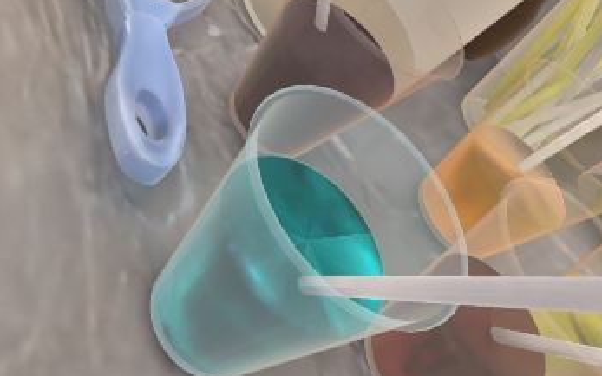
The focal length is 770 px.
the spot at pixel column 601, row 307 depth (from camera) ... 11.6 centimetres
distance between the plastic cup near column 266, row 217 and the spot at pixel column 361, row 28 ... 16.7 centimetres
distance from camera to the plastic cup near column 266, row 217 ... 18.6 centimetres
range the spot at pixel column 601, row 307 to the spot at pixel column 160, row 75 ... 21.1 centimetres
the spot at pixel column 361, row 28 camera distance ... 33.1 centimetres
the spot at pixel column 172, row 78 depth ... 29.7 centimetres
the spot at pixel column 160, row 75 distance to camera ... 29.3 centimetres
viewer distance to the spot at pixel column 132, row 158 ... 26.8 centimetres
